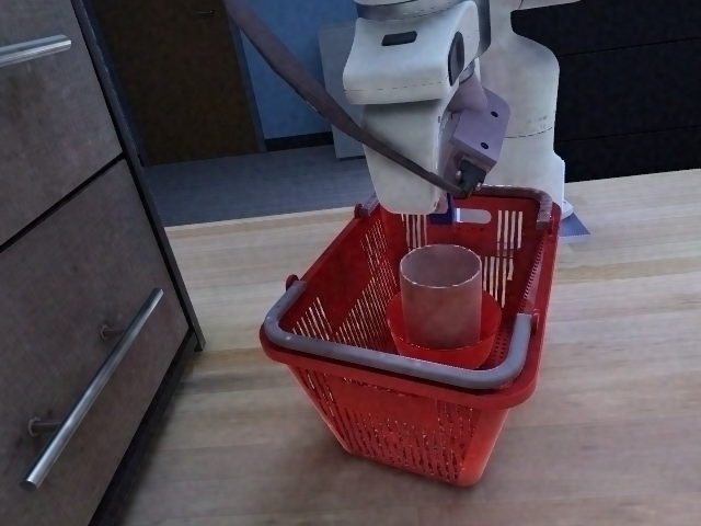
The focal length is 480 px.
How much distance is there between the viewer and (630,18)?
2.918ft

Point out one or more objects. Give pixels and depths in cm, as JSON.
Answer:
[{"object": "basket", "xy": [491, 400], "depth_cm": 27.6}]

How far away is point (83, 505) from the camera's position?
13.73 inches

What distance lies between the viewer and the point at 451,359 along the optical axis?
0.46 metres

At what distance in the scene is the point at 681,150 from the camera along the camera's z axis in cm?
101.6

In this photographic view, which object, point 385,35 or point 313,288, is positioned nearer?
point 385,35

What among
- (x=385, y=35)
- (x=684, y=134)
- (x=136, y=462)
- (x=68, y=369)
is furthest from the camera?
(x=684, y=134)

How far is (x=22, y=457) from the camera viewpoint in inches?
11.72

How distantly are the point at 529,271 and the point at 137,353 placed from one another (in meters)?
0.40

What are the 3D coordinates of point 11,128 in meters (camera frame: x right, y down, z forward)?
(-0.217, -0.086, 0.306)

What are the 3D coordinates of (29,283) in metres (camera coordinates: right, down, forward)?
(-0.213, 0.013, 0.316)

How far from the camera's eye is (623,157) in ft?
3.38

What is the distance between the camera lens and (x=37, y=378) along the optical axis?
1.036ft

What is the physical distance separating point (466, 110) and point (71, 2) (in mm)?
325

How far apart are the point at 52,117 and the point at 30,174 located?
0.05 metres

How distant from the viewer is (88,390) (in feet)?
1.07

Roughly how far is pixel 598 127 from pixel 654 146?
0.434 feet

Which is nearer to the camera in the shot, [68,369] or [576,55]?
[68,369]
